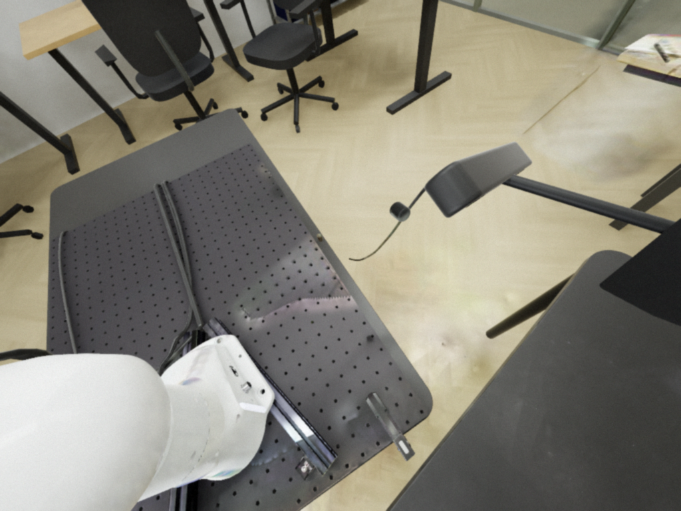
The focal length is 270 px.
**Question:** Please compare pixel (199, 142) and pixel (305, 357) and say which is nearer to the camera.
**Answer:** Pixel (305, 357).

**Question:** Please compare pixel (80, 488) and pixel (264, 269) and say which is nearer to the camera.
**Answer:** Pixel (80, 488).

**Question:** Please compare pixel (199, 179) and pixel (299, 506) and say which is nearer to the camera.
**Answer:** Pixel (299, 506).

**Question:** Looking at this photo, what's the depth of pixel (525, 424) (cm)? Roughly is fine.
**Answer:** About 45 centimetres.

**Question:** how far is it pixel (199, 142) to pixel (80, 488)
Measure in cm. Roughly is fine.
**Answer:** About 103 centimetres.

